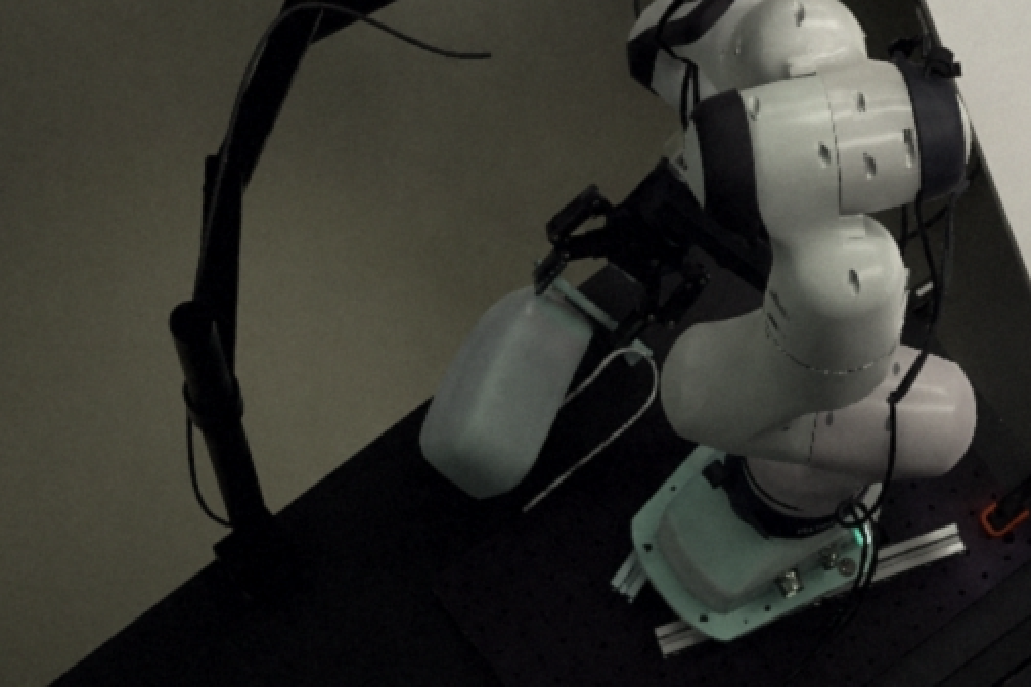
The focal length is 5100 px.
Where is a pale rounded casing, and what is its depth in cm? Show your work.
Pixel: (518, 383)
Endpoints: (451, 480), (570, 284)
Apparent size = √((570 - 451)² + (480 - 284)²) = 229 px
Real size ≈ 20.1 cm
Depth = focal length · real size / apparent size = 5100 · 20.1 / 229 = 447.6 cm
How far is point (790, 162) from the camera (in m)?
3.84
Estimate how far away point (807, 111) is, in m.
3.85
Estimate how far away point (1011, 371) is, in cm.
533.7
